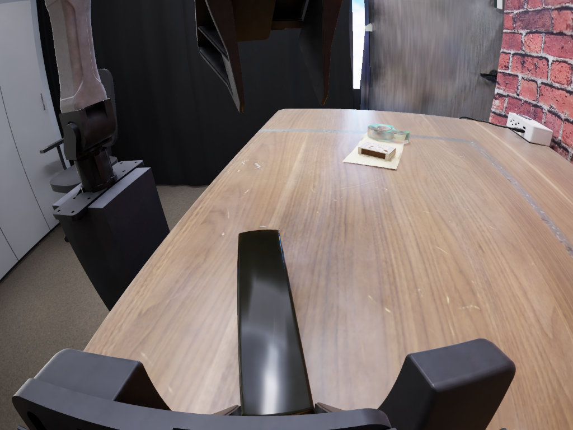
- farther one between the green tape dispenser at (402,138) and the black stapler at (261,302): green tape dispenser
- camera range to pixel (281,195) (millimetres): 362
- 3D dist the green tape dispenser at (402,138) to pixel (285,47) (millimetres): 1498
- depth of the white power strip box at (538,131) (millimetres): 512
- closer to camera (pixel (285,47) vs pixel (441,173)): pixel (441,173)
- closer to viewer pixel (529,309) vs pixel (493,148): pixel (529,309)
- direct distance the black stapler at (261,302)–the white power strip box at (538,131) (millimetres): 768
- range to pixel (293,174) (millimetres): 412
